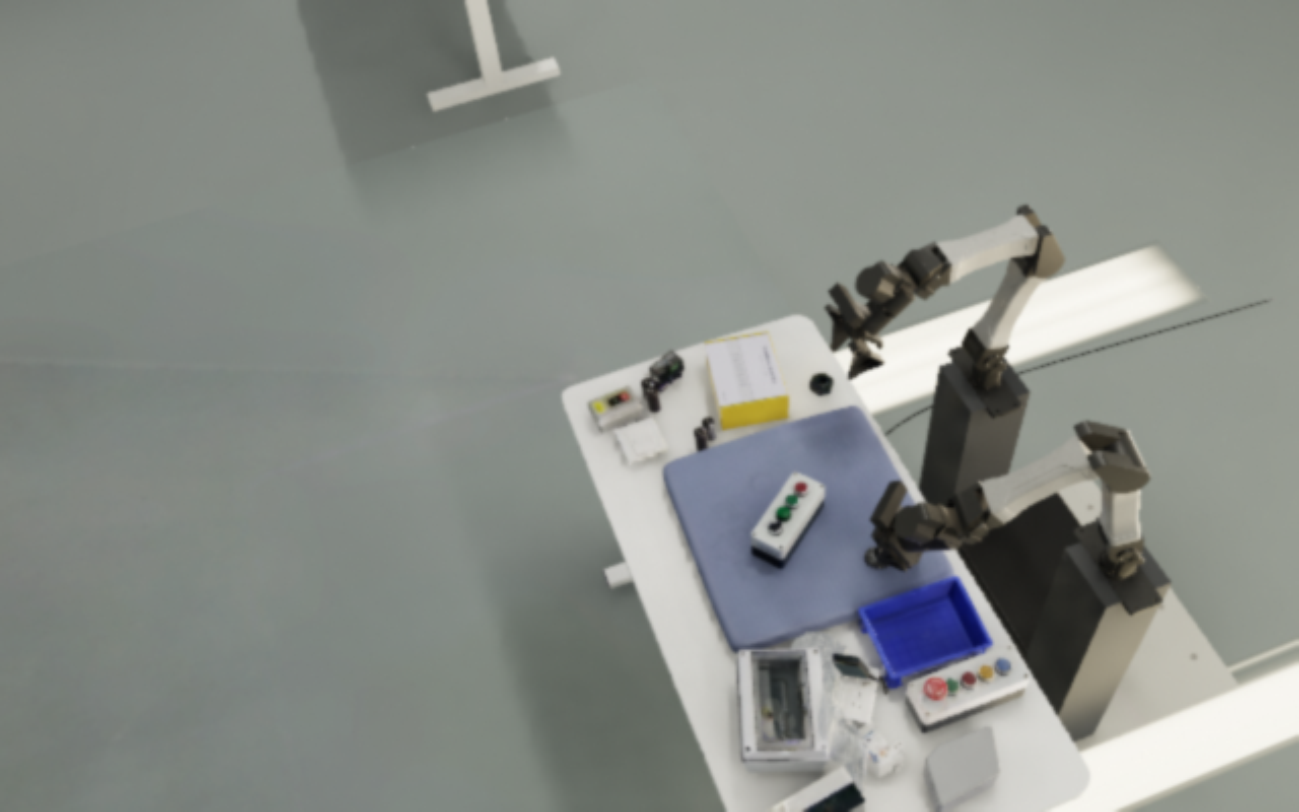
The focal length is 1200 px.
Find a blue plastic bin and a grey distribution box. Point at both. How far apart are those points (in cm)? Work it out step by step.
Blue plastic bin: pixel (924, 612), depth ≈ 224.7 cm
Grey distribution box: pixel (792, 721), depth ≈ 203.4 cm
Gap across the image ≈ 31.1 cm
Depth gap = 224.7 − 203.4 = 21.3 cm
Straight-line distance = √(gap across the image² + depth gap²) = √(31.1² + 21.3²) = 37.7 cm
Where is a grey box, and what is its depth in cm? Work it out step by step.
Position in the image: (969, 766)
Opposite edges: (925, 784), (998, 756)
Apparent span = √((998 − 925)² + (784 − 756)²) = 78 px
Physical span ≈ 13.0 cm
Distance from the camera = focal length × physical span ÷ apparent span = 1200 × 13.0 ÷ 78 = 200.0 cm
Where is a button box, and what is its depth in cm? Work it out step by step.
Position in the image: (782, 534)
Opposite edges: (761, 560), (813, 481)
Apparent span = √((813 − 761)² + (560 − 481)²) = 95 px
Physical span ≈ 18.3 cm
Distance from the camera = focal length × physical span ÷ apparent span = 1200 × 18.3 ÷ 95 = 231.2 cm
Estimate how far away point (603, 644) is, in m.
3.062
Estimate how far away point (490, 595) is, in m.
3.177
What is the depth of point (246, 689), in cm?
306.7
